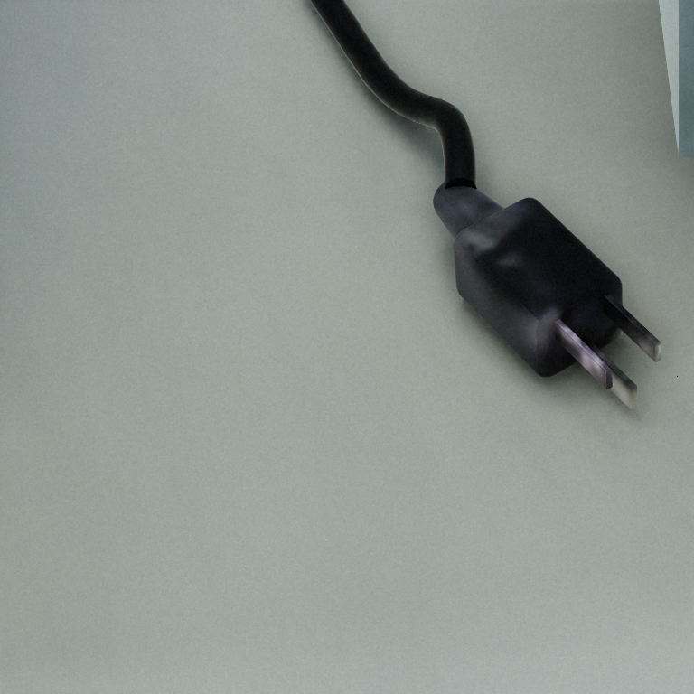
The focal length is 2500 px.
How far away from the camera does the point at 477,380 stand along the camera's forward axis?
541mm

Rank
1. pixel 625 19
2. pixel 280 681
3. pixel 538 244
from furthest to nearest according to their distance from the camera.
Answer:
pixel 625 19 > pixel 538 244 > pixel 280 681

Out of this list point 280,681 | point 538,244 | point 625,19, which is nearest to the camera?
point 280,681

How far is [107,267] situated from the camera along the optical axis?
57.6cm

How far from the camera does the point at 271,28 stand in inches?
24.75

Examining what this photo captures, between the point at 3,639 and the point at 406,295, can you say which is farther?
the point at 406,295

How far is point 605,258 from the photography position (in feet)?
1.847

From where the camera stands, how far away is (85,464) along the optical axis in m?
0.536

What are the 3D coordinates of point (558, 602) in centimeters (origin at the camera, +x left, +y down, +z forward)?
(-4.2, 5.1, 49.9)

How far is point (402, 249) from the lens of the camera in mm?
571

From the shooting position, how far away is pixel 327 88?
611 millimetres

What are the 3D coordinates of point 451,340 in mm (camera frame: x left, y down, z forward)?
(-23, -1, 550)

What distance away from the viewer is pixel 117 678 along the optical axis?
497mm

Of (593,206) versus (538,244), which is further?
(593,206)

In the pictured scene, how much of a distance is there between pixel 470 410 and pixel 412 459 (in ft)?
0.059

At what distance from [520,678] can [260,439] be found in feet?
0.275

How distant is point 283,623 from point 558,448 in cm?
7.1

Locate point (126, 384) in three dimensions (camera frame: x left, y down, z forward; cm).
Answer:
(4.9, 0.8, 55.0)

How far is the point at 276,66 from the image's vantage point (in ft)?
2.030

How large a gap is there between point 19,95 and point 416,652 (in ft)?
0.656

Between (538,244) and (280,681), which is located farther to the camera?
(538,244)

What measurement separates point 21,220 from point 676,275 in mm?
154

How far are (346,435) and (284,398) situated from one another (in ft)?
0.059
